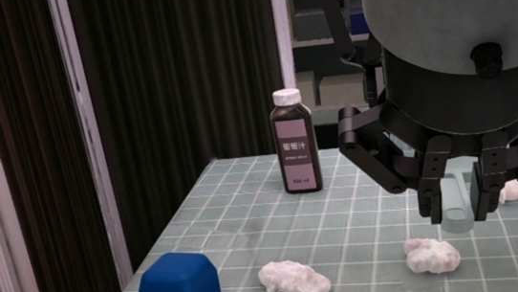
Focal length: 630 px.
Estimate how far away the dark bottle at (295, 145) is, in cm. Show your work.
Physical size ≈ 13.9 cm
Opposite edges: (288, 105), (305, 193)
Apparent size = sqrt((305 - 288)^2 + (193 - 105)^2) = 90 px
Depth = focal length * physical size / apparent size = 630 * 13.9 / 90 = 97.3 cm
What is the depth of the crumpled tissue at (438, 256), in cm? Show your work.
Physical size ≈ 5.8 cm
Opposite edges: (407, 256), (460, 256)
Apparent size = 460 - 407 = 53 px
Depth = focal length * physical size / apparent size = 630 * 5.8 / 53 = 68.9 cm
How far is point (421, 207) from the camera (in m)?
0.388
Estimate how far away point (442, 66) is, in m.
0.239
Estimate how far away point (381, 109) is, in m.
0.316
